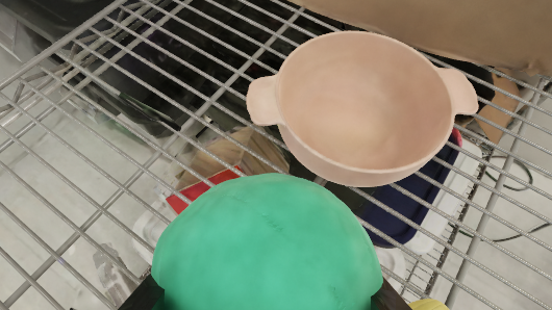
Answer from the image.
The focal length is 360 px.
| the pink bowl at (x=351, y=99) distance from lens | 30.3cm |
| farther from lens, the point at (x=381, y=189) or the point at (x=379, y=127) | the point at (x=381, y=189) |
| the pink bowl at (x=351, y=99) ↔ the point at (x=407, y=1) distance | 10.6cm |
